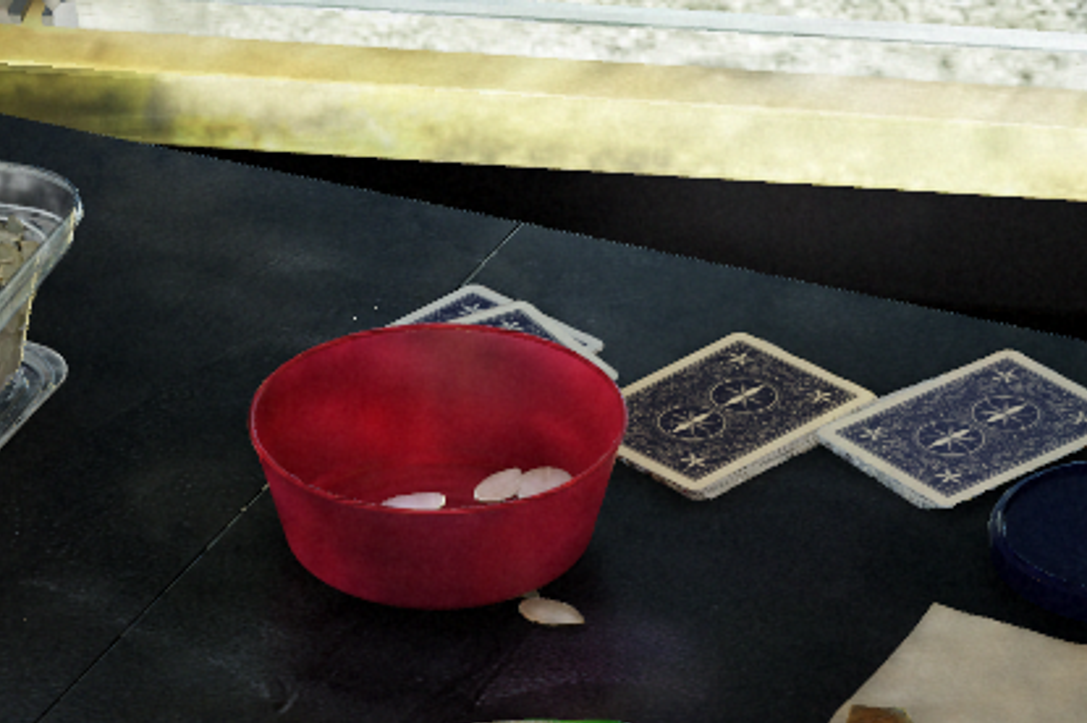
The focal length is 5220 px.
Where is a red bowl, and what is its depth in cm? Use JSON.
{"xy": [430, 425], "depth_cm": 169.2}
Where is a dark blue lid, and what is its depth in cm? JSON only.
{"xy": [1054, 551], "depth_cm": 163.3}
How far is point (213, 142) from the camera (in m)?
1.98
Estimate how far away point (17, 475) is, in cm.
169.0
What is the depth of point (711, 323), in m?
1.78
